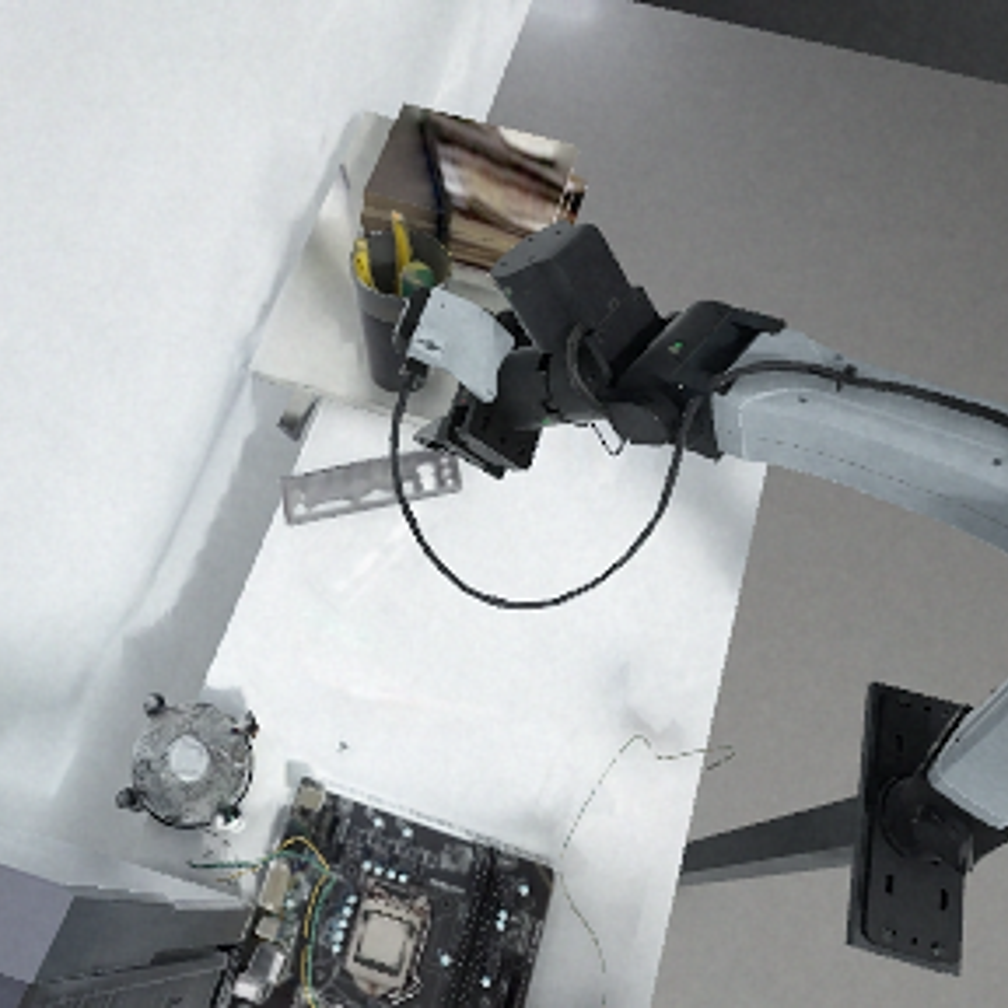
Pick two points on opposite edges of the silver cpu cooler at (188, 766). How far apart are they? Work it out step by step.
True span ≈ 9.4 cm
Opposite edges: (177, 828), (200, 704)
Span in the image = √((200 - 177)² + (828 - 704)²) = 126 px
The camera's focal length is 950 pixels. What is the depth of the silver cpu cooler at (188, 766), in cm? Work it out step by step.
Depth = focal length · true span / span in the image = 950 · 9.4 / 126 = 70.9 cm
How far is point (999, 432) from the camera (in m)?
0.426
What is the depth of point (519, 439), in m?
0.679
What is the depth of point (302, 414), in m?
0.880
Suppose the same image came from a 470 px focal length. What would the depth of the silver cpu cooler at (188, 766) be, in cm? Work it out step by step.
Depth = focal length · true span / span in the image = 470 · 9.4 / 126 = 35.1 cm
